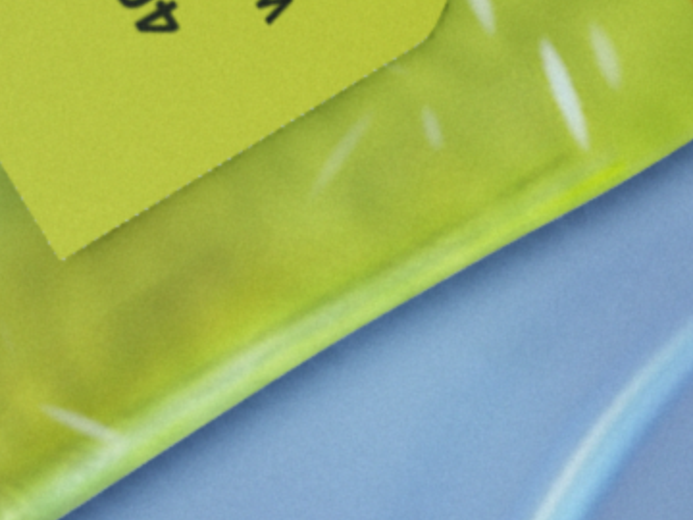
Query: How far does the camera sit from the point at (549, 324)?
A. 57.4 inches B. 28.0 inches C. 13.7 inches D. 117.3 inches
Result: B.
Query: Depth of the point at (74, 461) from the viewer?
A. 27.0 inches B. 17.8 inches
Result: A.
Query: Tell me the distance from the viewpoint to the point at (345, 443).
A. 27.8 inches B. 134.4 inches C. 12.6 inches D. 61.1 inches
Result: A.
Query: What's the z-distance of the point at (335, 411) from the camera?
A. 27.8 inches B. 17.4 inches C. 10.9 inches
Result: A.
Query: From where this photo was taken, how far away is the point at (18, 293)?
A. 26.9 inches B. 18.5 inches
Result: A.
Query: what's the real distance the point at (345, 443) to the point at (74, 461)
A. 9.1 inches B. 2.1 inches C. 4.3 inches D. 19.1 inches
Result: B.
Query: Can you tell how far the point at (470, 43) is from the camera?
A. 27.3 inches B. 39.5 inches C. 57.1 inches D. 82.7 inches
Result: A.
